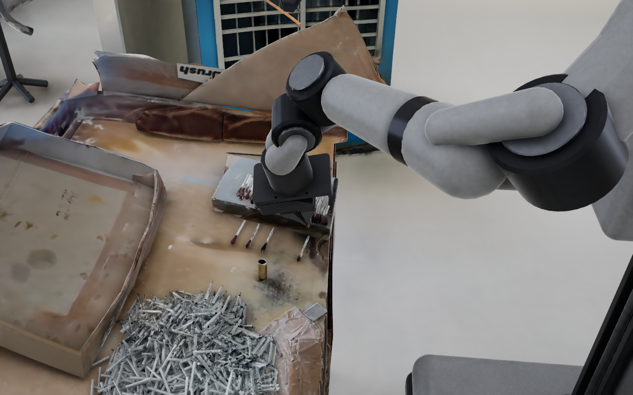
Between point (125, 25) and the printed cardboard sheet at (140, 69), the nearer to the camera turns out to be the printed cardboard sheet at (140, 69).
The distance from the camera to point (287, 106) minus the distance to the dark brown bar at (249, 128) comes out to -16.8 inches.
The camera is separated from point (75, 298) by 32.2 inches.
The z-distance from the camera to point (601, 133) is 16.9 inches.
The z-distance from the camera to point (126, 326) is 30.8 inches.
